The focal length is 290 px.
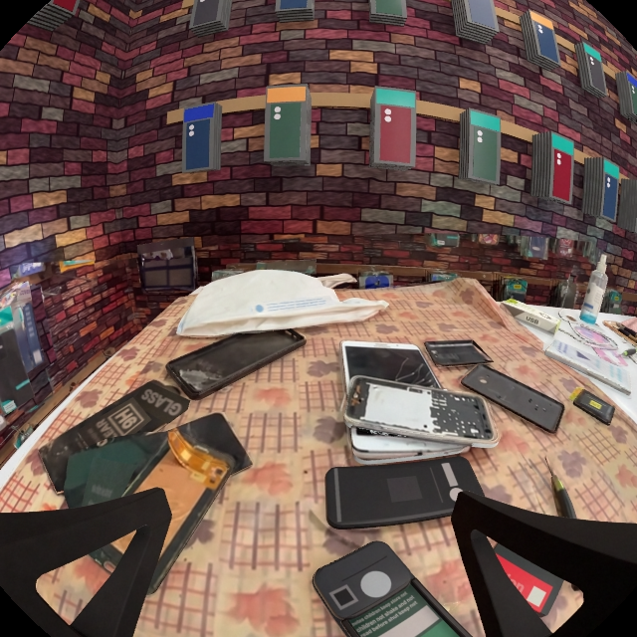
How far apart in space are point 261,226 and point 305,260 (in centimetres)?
17.2

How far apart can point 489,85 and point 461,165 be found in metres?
0.340

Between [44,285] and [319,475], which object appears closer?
[319,475]

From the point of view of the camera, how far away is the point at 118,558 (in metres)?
0.104

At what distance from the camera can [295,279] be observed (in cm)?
55.0

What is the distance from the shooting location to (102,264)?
775 millimetres

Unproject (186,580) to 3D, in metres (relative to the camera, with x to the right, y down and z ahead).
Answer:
(-0.079, 0.157, 0.107)

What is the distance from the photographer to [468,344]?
1.256 feet

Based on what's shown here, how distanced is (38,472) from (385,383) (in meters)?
0.358

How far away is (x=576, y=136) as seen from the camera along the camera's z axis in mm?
581

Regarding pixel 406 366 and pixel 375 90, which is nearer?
pixel 406 366

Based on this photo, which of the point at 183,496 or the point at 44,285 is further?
the point at 44,285

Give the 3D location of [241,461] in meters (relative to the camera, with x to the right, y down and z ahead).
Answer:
(-0.061, 0.113, 0.202)

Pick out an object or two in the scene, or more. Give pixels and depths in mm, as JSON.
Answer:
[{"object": "black phone case", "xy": [205, 365], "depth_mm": 326}, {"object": "black rounded slab", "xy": [344, 490], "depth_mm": 176}, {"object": "white carry bag", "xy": [299, 303], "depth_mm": 462}, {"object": "black screen guard card", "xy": [122, 419], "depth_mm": 226}]

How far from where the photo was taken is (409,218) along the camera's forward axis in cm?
78.8

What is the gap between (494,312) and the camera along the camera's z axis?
1.585 feet

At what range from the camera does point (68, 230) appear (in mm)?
596

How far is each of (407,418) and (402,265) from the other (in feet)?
2.247
